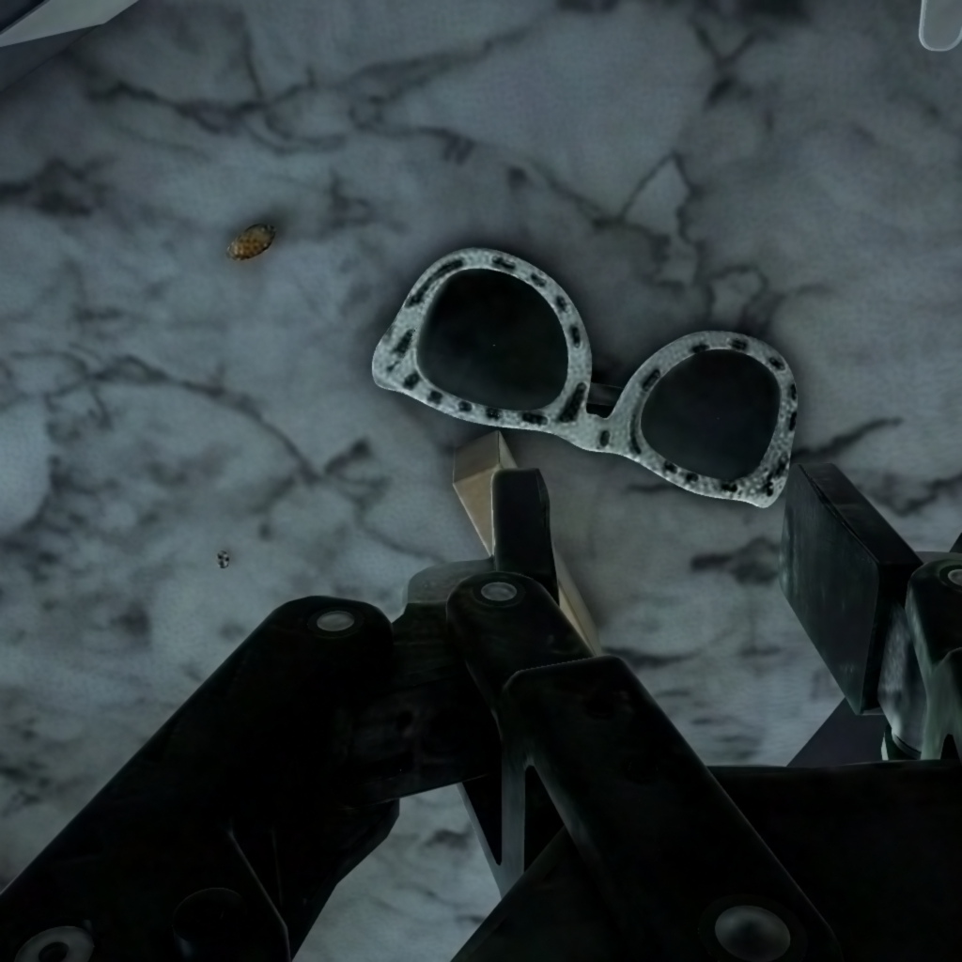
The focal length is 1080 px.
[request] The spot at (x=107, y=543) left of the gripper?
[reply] yes
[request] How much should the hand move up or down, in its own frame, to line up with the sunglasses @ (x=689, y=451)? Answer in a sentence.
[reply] You'd move 3.5 centimetres down.
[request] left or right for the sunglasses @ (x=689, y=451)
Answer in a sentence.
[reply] The answer is right.
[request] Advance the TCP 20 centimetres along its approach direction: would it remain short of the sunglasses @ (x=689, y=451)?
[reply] no
